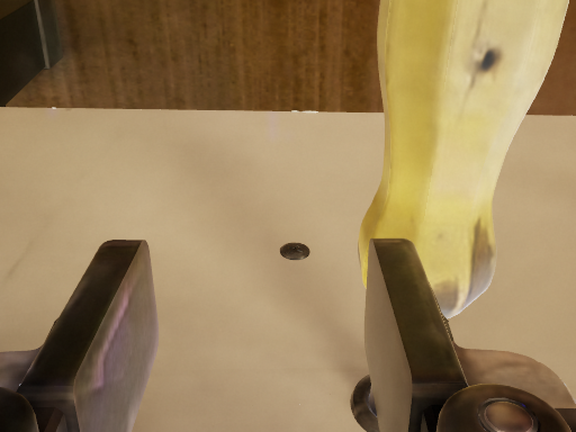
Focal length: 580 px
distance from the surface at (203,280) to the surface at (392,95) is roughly 0.14 m
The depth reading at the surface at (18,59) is 0.78 m.
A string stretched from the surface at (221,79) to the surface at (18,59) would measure 0.31 m.
